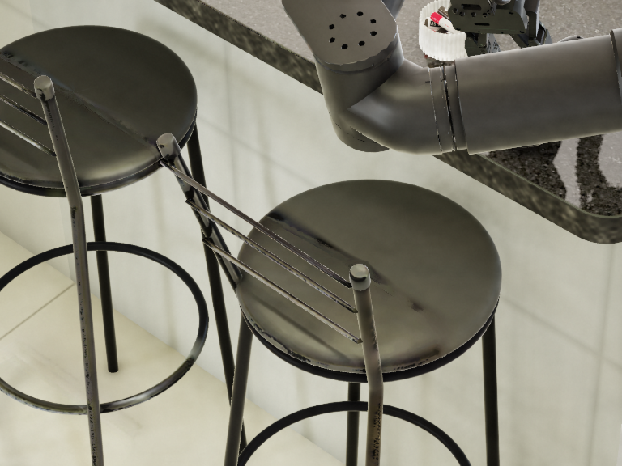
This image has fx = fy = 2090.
<question>For this image, determine the depth of the black bar stool seen at <81, 142>. Reply in plain English.</question>
<answer>Along the camera's viewing axis, the black bar stool seen at <81, 142> is 2.78 metres out.</answer>
<question>Is distance camera to pixel <551, 237> smaller than 5 metres? Write 1 for yes and 0 for no.</question>
<answer>1</answer>
<question>For the log: distance between the black bar stool seen at <81, 142> and pixel <461, 109>? Reply in plain English.</question>
<answer>The actual distance between the black bar stool seen at <81, 142> and pixel <461, 109> is close to 1.09 metres.</answer>
<question>Pixel <461, 109> or pixel <93, 222>, which one's closer? Reply in plain English.</question>
<answer>Weighing pixel <93, 222> against pixel <461, 109> for camera distance, the nearer is pixel <461, 109>.</answer>
<question>What distance is there between pixel <594, 137> and pixel <270, 401>? Reply in plain English.</question>
<answer>Measured point to point, pixel <594, 137> and pixel <270, 401> are 1.21 metres apart.</answer>
<question>Tell me the distance from the viewpoint to pixel <539, 263>. Reply in plain English.</question>
<answer>From the lens, pixel <539, 263> is about 2.68 metres away.</answer>
<question>Distance between pixel <539, 263> and pixel <83, 124> please
Reply in plain English.</question>
<answer>distance from pixel <539, 263> to pixel <83, 124> is roughly 0.64 metres</answer>
<question>Which of these is closer to the viewer: pixel <270, 401> or pixel <83, 124>? Reply in plain English.</question>
<answer>From the camera's viewpoint, the closer of pixel <270, 401> and pixel <83, 124> is pixel <83, 124>.</answer>
